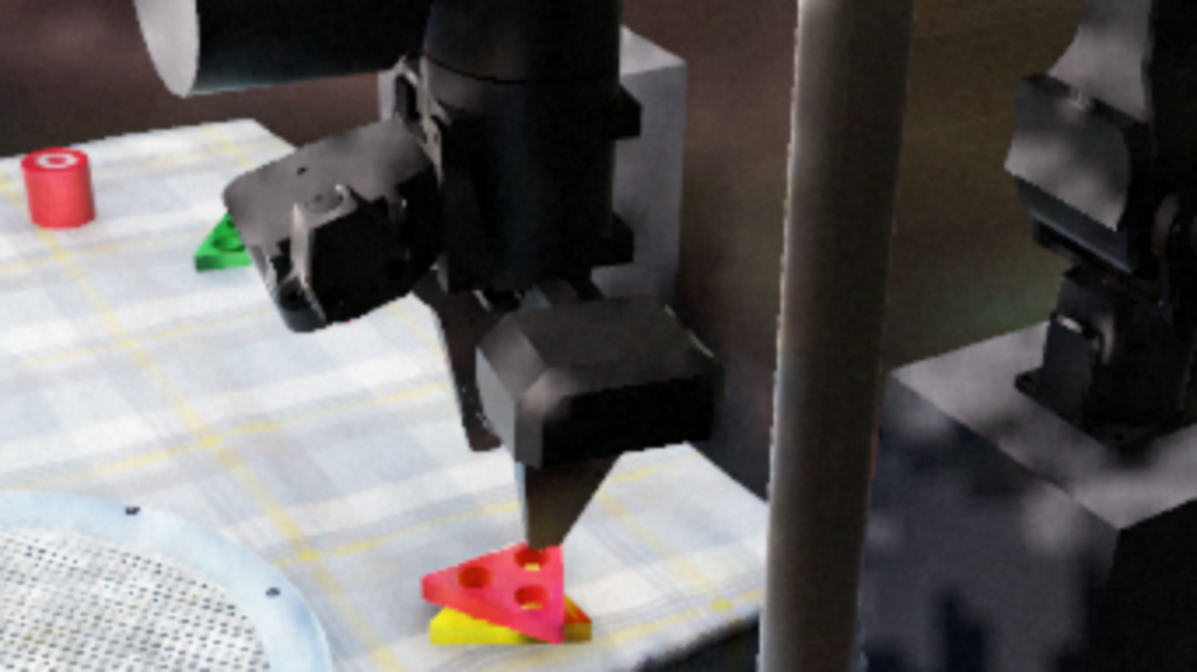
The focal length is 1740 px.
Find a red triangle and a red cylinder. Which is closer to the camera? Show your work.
Red triangle: pixel (519, 565), depth ≈ 59.6 cm
Red cylinder: pixel (68, 176), depth ≈ 79.3 cm
Comparison: 59.6 < 79.3
Closer to the camera: red triangle
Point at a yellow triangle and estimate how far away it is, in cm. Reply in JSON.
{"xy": [463, 631], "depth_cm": 57.0}
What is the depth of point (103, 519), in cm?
59.4
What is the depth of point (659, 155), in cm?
109.0
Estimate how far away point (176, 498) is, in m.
0.63
